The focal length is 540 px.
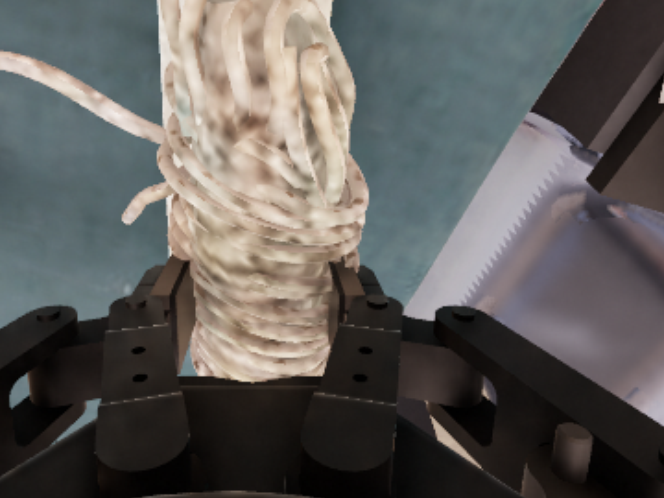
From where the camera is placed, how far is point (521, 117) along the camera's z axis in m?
0.257

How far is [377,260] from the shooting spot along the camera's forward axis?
0.299 metres

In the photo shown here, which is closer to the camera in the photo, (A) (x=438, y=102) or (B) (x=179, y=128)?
(B) (x=179, y=128)

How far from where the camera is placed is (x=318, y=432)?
2.89 inches

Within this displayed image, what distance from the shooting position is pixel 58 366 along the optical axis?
11.3 cm

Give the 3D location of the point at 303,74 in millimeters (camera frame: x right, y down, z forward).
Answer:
(-6, -37, 110)

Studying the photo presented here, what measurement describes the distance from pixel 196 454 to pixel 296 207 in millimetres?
63

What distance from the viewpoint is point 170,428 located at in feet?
0.236

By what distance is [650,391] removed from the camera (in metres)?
0.375

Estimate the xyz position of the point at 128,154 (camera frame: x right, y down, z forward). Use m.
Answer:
(-0.096, -0.044, 0.241)

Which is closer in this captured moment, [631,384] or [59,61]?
[59,61]

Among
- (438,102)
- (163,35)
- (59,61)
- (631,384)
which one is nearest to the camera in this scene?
(163,35)

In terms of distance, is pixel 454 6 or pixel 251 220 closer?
pixel 251 220

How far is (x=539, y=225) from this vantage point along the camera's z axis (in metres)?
0.490

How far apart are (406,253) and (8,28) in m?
0.216

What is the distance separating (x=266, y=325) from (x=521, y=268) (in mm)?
396

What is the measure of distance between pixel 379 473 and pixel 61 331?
0.076 metres

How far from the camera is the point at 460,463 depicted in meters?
0.083

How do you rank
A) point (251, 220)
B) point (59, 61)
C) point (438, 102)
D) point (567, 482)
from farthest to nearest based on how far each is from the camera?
point (438, 102) > point (59, 61) > point (251, 220) > point (567, 482)

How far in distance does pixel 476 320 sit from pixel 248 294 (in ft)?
0.193

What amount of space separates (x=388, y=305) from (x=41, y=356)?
0.076m

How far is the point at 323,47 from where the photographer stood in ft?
0.374

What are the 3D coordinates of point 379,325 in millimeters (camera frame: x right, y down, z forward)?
(9, 16, 119)
